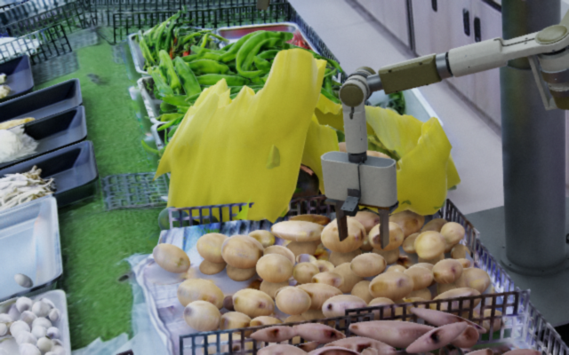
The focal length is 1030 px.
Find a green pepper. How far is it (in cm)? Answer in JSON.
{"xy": [245, 48], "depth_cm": 291.4}
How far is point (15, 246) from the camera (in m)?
2.398
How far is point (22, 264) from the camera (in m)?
2.314
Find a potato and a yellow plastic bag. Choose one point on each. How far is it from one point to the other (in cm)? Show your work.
Potato: pixel (369, 262), depth ≈ 201.8 cm
Yellow plastic bag: pixel (283, 97), depth ≈ 215.1 cm
Gap across the image ≈ 37.5 cm
Depth gap = 215.1 − 201.8 = 13.3 cm
Total distance = √(gap across the image² + depth gap²) = √(37.5² + 13.3²) = 39.8 cm
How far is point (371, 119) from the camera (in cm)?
234.7
